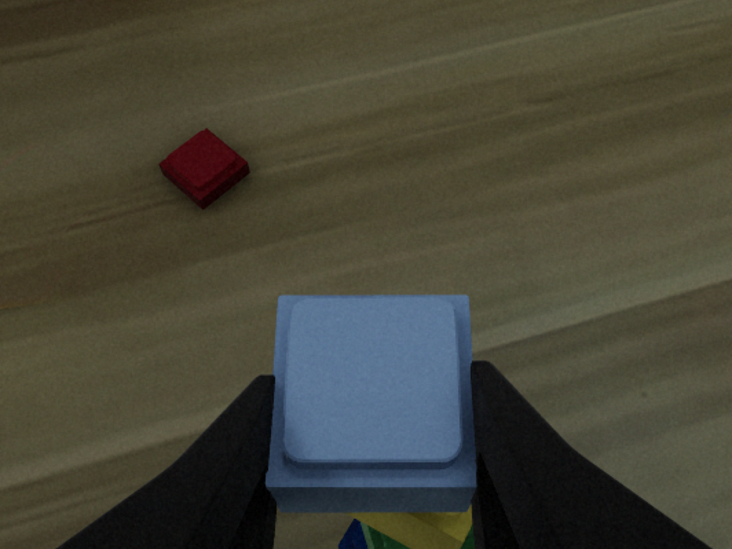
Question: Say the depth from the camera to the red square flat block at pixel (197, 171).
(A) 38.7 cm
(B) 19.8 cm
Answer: A

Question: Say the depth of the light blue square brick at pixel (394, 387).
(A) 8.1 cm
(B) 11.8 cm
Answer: B

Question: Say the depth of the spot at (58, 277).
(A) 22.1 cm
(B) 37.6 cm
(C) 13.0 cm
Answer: B

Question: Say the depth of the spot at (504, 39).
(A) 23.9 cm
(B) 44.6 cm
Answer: B

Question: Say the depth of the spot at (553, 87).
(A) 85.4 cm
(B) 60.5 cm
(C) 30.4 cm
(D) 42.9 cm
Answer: D

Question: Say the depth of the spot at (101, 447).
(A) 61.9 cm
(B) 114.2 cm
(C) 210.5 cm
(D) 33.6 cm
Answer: D

